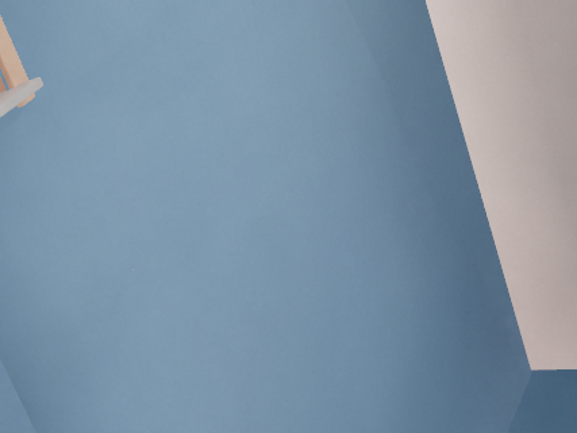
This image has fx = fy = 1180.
The estimated depth of pixel x=369, y=390 from the camera is 1.68 metres.
When pixel x=22, y=176 and pixel x=252, y=271 are compared by distance to the camera, the closer is pixel x=22, y=176.
The camera sees pixel x=354, y=332 at a depth of 1.65 metres.
From where the picture was taken, pixel x=185, y=81 is about 1.34 metres away.
